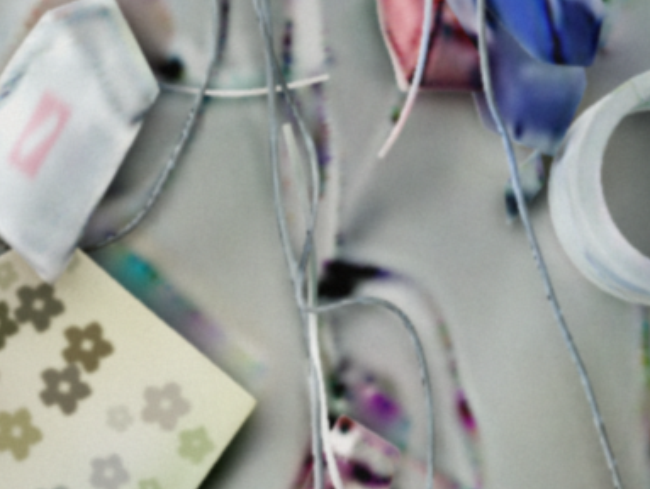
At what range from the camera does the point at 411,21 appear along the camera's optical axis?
3.447 feet

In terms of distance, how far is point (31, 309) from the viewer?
1.02 meters

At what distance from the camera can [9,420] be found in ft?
3.33

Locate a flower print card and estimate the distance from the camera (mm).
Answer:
(28, 445), 1014 mm

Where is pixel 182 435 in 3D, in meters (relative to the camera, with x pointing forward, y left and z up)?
(1.023, 0.061, -0.082)

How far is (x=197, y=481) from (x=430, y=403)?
0.11m

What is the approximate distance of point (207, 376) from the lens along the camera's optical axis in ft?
3.37

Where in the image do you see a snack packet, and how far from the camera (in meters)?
(372,479), 1.030 meters

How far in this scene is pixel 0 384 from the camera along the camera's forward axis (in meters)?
1.01

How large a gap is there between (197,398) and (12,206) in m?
0.12

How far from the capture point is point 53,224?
1018mm

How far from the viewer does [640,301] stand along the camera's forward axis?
1.05 meters

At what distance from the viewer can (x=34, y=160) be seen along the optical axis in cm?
102.1

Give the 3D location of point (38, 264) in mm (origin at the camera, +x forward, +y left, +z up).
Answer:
(1016, 123, -8)

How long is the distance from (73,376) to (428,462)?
0.16m

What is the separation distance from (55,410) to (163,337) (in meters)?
0.06

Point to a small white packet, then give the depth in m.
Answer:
(78, 131), 1.025 m
